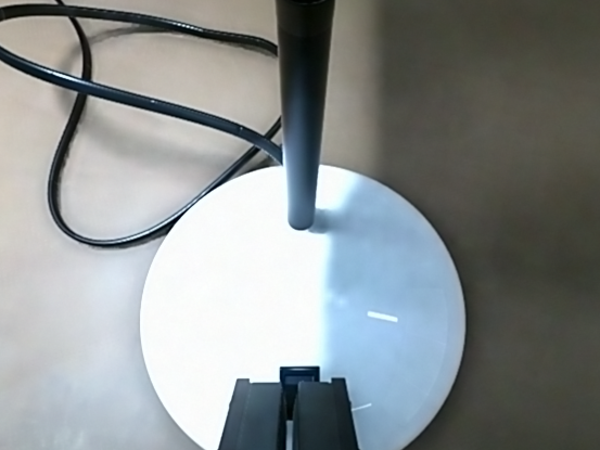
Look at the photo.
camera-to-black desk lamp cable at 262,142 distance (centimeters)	19
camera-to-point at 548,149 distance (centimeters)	23
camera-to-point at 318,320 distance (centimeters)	16
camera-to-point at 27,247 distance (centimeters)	22
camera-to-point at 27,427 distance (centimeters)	18
